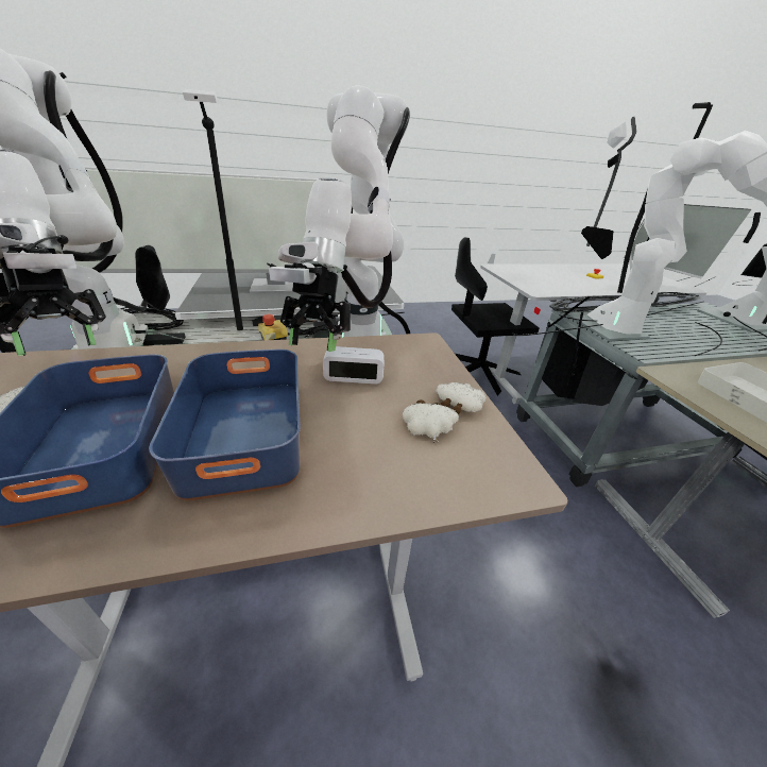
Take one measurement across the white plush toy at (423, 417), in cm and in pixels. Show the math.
Physical size: about 9.3 cm
Opposite edges: (405, 409), (450, 430)
Apparent size = sqrt((450 - 405)^2 + (430 - 409)^2) = 50 px
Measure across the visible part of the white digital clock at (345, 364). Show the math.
Physical size: about 13.4 cm
Opposite edges: (323, 363), (383, 367)
Apparent size = sqrt((383 - 323)^2 + (367 - 363)^2) = 60 px
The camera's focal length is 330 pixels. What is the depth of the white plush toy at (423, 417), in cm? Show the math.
Distance from the camera = focal length * physical size / apparent size = 330 * 9.3 / 50 = 61.4 cm
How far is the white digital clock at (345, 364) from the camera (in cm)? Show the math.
Distance from the camera = focal length * physical size / apparent size = 330 * 13.4 / 60 = 73.7 cm
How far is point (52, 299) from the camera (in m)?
0.58
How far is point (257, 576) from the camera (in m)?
1.21
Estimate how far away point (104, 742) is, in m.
0.85
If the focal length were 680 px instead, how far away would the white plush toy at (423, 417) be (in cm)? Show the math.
Distance from the camera = focal length * physical size / apparent size = 680 * 9.3 / 50 = 126.5 cm
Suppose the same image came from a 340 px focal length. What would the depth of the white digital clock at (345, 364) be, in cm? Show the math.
Distance from the camera = focal length * physical size / apparent size = 340 * 13.4 / 60 = 75.9 cm
